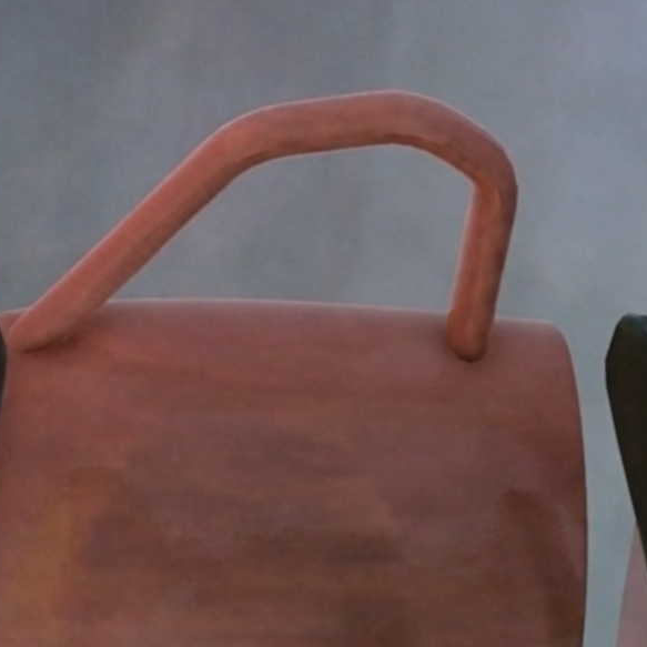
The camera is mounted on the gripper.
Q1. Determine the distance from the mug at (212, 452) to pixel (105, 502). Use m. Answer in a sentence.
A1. Taking depth into account, the mug at (212, 452) and pixel (105, 502) are 0.016 metres apart.

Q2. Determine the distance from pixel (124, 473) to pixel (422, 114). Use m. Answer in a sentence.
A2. Taking depth into account, pixel (124, 473) and pixel (422, 114) are 0.064 metres apart.

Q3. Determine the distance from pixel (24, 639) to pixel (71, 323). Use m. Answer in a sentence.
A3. Taking depth into account, pixel (24, 639) and pixel (71, 323) are 0.046 metres apart.

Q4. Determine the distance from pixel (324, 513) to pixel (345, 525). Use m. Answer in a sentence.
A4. Taking depth into account, pixel (324, 513) and pixel (345, 525) are 0.003 metres apart.

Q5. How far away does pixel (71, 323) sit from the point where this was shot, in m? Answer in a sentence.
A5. The z-distance from the camera to pixel (71, 323) is 0.189 metres.

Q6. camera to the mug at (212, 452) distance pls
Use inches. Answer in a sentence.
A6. The estimated depth of the mug at (212, 452) from the camera is 7.0 inches.

